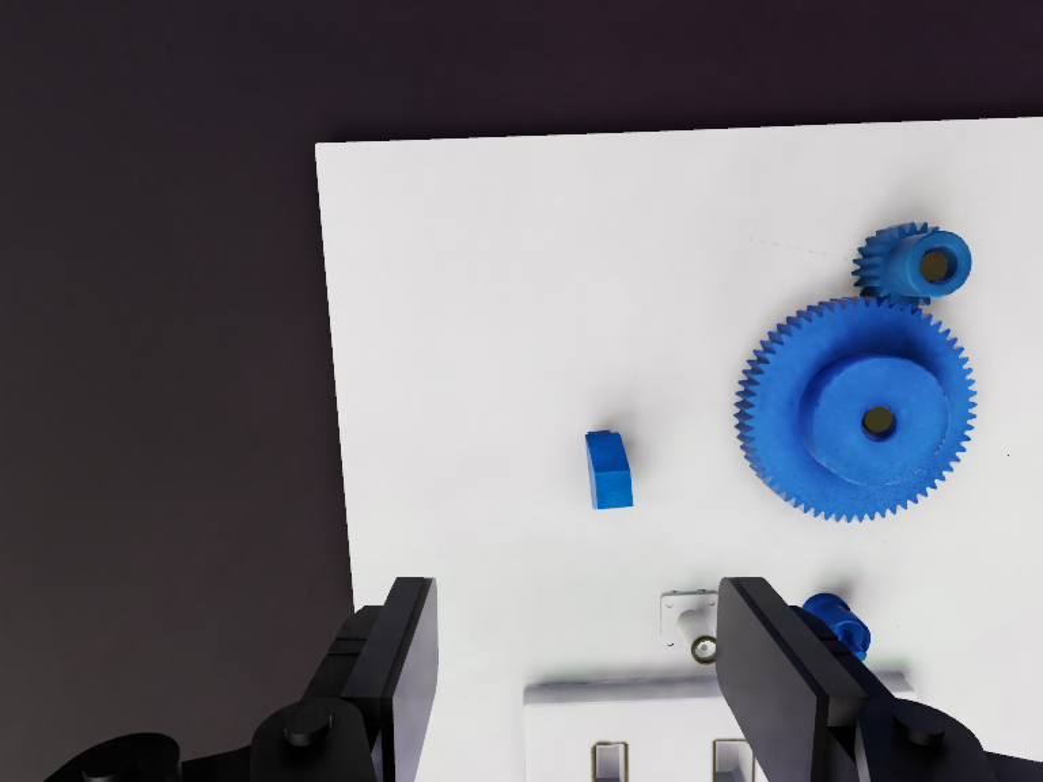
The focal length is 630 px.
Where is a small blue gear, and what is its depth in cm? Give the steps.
Position in the image: (877, 277)
Opposite edges: (907, 303), (917, 222)
Size in pixels = sqrt((917 - 907)^2 + (303 - 222)^2) = 82 px
Actual size: about 2.1 cm
Distance from the camera = focal length * actual size / size in pixels = 630 * 2.1 / 82 = 16.1 cm
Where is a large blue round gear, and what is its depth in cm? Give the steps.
Position in the image: (835, 361)
Opposite edges: (740, 409), (969, 409)
Size in pixels = 969 - 740 = 229 px
Actual size: about 6.1 cm
Distance from the camera = focal length * actual size / size in pixels = 630 * 6.1 / 229 = 16.8 cm
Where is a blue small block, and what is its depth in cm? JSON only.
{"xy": [605, 493], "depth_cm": 15.7}
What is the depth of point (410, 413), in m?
0.179
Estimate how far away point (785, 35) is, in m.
0.169
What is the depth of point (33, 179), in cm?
17.5
